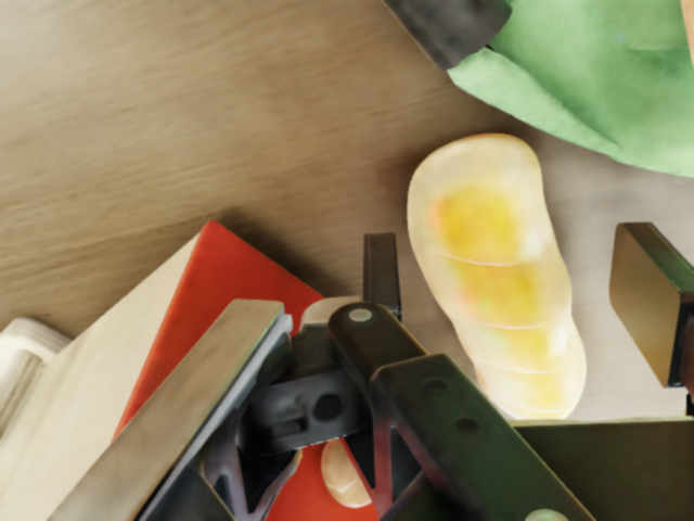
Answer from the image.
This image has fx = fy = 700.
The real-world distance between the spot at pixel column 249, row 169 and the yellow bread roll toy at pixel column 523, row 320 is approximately 79 mm.
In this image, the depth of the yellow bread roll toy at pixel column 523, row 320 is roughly 172 mm.
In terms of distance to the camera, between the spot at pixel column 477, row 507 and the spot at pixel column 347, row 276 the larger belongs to the spot at pixel column 347, row 276.
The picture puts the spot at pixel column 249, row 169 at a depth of 181 mm.
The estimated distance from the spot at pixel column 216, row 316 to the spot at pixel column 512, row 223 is 73 mm.
